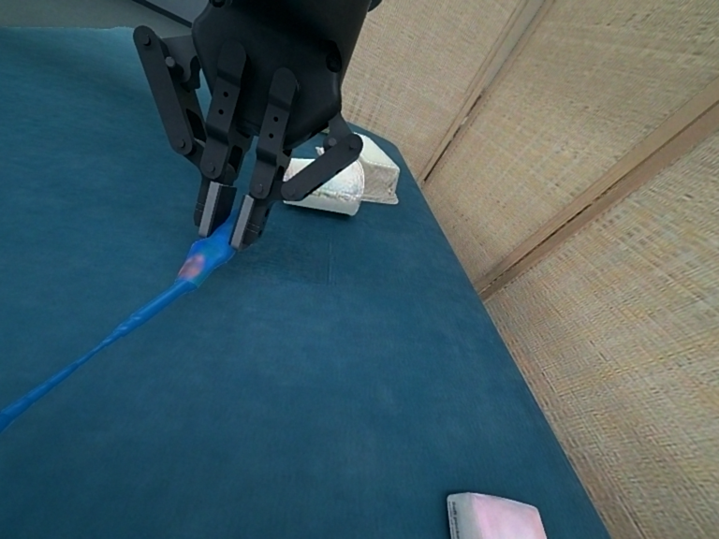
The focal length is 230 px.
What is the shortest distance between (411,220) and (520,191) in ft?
1.232

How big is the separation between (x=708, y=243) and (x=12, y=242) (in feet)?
2.405

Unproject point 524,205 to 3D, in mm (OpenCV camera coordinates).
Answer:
(410, -159, 568)

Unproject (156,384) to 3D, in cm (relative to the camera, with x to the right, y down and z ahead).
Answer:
(-11.5, 6.5, 13.0)

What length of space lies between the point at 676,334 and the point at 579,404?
0.576ft

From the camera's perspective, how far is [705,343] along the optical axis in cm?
30.3

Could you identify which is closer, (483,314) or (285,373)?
(285,373)

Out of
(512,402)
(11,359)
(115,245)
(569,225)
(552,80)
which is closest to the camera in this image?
(11,359)

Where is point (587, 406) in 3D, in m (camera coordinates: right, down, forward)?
(0.391, 0.235, 0.392)

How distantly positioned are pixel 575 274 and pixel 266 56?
59.4 cm

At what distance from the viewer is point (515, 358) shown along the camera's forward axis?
51.8 centimetres

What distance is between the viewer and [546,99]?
0.553m

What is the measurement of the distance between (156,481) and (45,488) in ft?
0.126

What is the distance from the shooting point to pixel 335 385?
168 mm

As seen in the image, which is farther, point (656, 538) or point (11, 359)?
point (656, 538)

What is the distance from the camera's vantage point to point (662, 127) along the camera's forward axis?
15.06 inches

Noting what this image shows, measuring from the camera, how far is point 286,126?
0.129 meters

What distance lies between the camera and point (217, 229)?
0.497ft

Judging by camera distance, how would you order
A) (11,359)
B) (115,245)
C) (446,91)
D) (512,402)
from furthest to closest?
1. (446,91)
2. (512,402)
3. (115,245)
4. (11,359)

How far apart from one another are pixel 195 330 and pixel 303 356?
76 millimetres

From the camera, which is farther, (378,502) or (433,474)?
(433,474)

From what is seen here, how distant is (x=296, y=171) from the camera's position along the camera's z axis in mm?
262

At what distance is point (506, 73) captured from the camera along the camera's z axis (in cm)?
65.4
